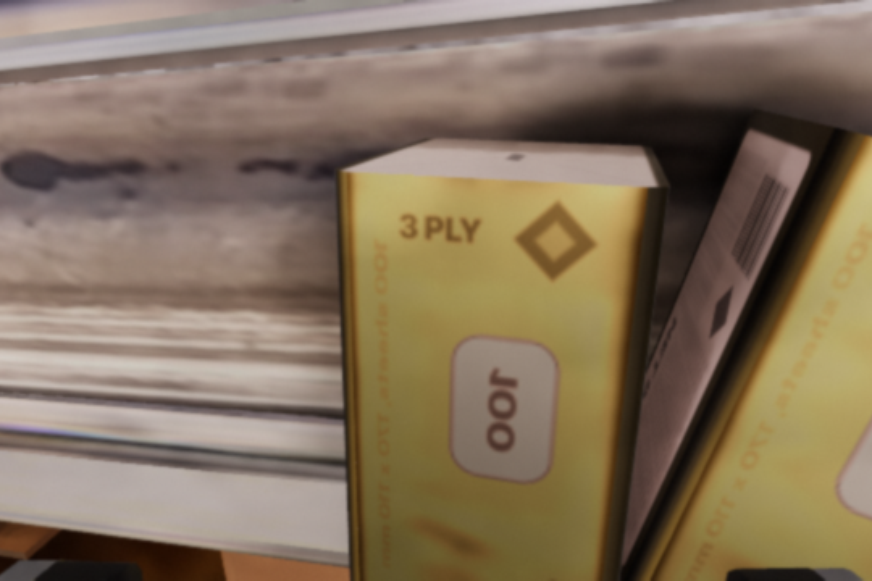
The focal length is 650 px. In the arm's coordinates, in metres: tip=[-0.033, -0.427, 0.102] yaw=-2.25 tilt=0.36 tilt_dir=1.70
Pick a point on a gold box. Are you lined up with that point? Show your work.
Gold box: at (549, 288)
Spot straight below the gripper: (503, 402)
Error right in the image ≈ 0.009 m
Error up in the image ≈ 0.028 m
Image right, in the arm's axes = (cos(yaw), sin(yaw)) = (cos(-2.25), sin(-2.25)) = (-0.628, -0.778)
Image up, in the arm's axes = (-sin(yaw), cos(yaw)) = (0.778, -0.628)
Move = error right × image right + error up × image up = 0.009 × (-0.628, -0.778) + 0.028 × (0.778, -0.628) = (0.016, -0.025) m
Goal = tip + move = (-0.033, -0.427) + (0.016, -0.025) = (-0.017, -0.452) m
Length of the move = √(0.016² + (-0.025)²) = 0.030 m
Lined up (within 0.02 m)? 0.030 ≥ 0.02, so no
